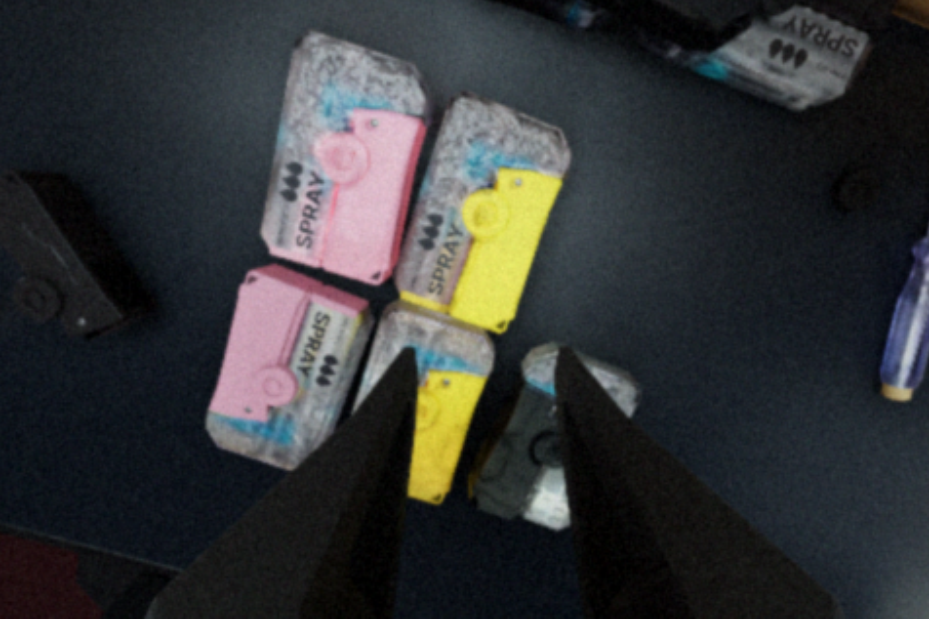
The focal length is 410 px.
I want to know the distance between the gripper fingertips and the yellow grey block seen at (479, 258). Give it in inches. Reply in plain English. Distance from the claw tips to the yellow grey block seen at (479, 258) is estimated at 2.7 inches.
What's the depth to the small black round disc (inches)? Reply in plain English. The picture puts the small black round disc at a depth of 7.8 inches.
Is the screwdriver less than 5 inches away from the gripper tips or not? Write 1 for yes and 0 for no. 0
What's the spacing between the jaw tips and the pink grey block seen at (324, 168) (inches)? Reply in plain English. The pink grey block seen at (324, 168) lies roughly 4.3 inches from the fingertips.
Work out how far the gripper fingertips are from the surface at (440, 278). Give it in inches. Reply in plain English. The distance from the fingertips to the surface at (440, 278) is 2.8 inches.
